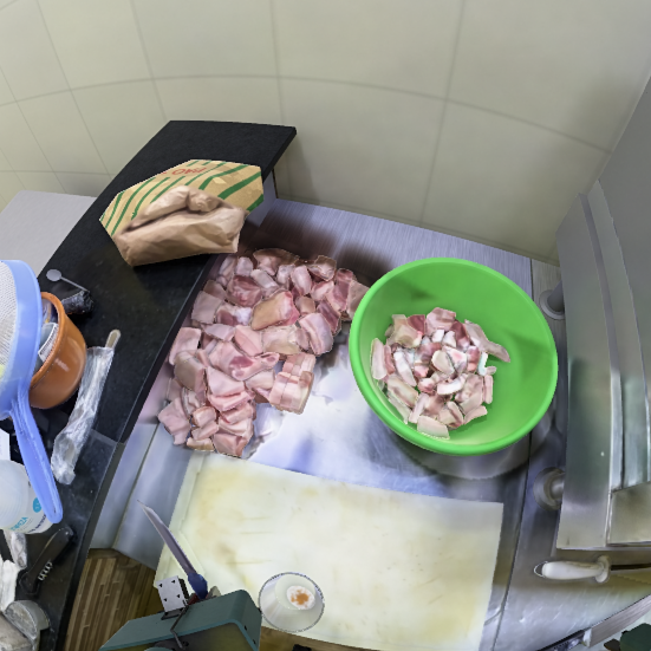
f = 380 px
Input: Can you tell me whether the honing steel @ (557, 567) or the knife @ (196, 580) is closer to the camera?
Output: The knife
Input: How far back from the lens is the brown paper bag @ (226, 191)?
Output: 0.533 metres
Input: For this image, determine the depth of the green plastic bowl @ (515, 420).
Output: 0.505 metres
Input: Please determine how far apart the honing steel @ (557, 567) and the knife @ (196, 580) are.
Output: 0.531 metres
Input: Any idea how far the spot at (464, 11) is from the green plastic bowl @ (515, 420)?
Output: 0.636 metres
